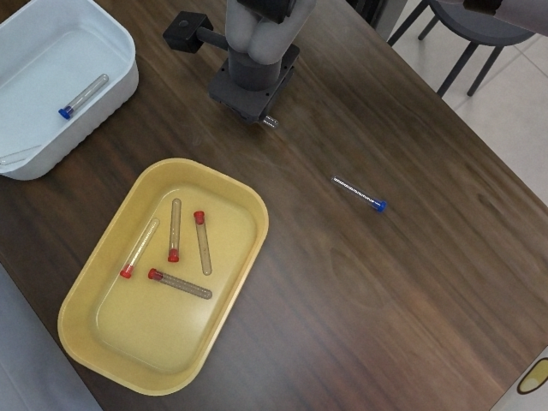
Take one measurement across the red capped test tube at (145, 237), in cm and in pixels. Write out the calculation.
Actual size ≈ 7.4 cm
Edge pixels: (126, 272), (157, 218)
Size in pixels = √((157 - 126)² + (272 - 218)²) = 62 px
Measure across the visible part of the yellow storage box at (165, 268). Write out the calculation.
Actual size ≈ 25.1 cm
Edge pixels: (110, 379), (214, 170)
Size in pixels = √((214 - 110)² + (379 - 170)²) = 233 px
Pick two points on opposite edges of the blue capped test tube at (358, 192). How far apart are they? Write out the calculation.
Actual size ≈ 7.5 cm
Edge pixels: (330, 176), (380, 205)
Size in pixels = √((380 - 330)² + (205 - 176)²) = 58 px
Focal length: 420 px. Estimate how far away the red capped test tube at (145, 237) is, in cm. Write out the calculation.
Distance = focal length × actual size / size in pixels = 420 × 7.4 / 62 = 50.1 cm
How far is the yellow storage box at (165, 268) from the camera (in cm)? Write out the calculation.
Distance = focal length × actual size / size in pixels = 420 × 25.1 / 233 = 45.2 cm
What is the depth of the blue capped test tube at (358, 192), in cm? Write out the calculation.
Distance = focal length × actual size / size in pixels = 420 × 7.5 / 58 = 54.3 cm
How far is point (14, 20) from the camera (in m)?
0.523
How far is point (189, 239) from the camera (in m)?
0.527
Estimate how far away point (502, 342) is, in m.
0.521
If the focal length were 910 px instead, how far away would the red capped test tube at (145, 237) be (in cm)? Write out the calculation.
Distance = focal length × actual size / size in pixels = 910 × 7.4 / 62 = 108.6 cm
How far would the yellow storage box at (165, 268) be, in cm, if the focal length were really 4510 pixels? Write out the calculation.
Distance = focal length × actual size / size in pixels = 4510 × 25.1 / 233 = 485.8 cm
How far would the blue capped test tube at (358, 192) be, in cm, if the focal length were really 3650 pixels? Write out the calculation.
Distance = focal length × actual size / size in pixels = 3650 × 7.5 / 58 = 472.0 cm
